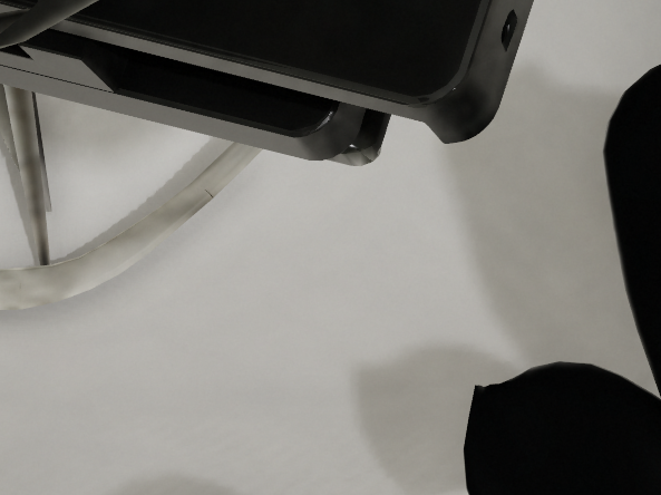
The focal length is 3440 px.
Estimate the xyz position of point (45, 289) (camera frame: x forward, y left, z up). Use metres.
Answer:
(0.444, 0.037, -0.005)

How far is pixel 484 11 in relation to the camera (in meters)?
0.295

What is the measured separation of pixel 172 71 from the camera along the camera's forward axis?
1.057 feet

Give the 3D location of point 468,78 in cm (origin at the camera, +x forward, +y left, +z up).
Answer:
(29.6, -1.2, 1.4)

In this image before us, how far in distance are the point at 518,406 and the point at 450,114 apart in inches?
3.30

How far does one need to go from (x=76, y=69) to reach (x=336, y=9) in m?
0.031

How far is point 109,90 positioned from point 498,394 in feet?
0.243

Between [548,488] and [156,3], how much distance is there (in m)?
0.094

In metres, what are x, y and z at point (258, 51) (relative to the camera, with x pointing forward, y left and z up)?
(0.300, 0.006, 0.017)

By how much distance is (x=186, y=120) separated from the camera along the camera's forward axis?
32.6cm

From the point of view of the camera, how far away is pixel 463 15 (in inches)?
11.65

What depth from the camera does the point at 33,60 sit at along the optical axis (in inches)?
12.58

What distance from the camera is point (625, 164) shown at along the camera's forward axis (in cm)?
38.1

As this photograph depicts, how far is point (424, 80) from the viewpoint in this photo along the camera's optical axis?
29.5 centimetres

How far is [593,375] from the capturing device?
1.232 feet

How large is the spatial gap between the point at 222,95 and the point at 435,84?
0.032 meters

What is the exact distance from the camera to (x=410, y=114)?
11.75 inches

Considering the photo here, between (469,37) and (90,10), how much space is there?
1.37 inches
